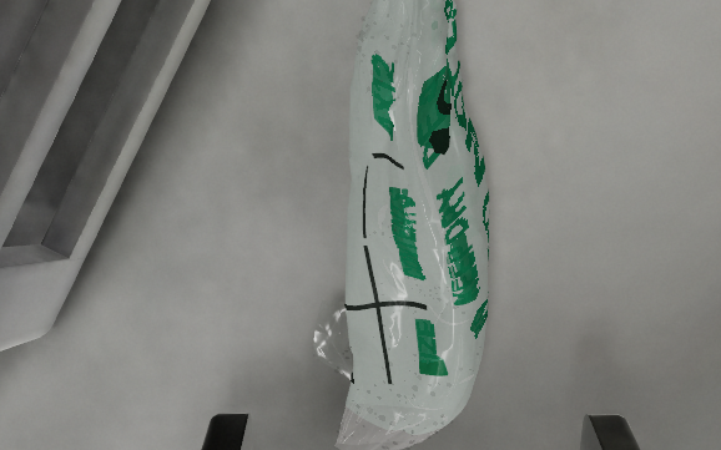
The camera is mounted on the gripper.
Q: Find which of the point at x=33, y=6 and the point at x=338, y=24 lies farther from the camera.
A: The point at x=338, y=24, it's more distant.
Q: distance from camera to the white plastic bag seen at x=402, y=324?
A: Roughly 20.8 cm.
Q: Give me the depth of the point at x=16, y=79.
A: 16.2 cm.
Q: Is the point at x=9, y=301 farther from the camera than the point at x=175, y=257?
A: Nope
Q: Tell me how far into the scene the point at x=157, y=360 sits, measured from the camera.
A: I'd say 22.9 cm.
Q: What's the camera depth reading for the point at x=297, y=392?
A: That's 22.8 cm.
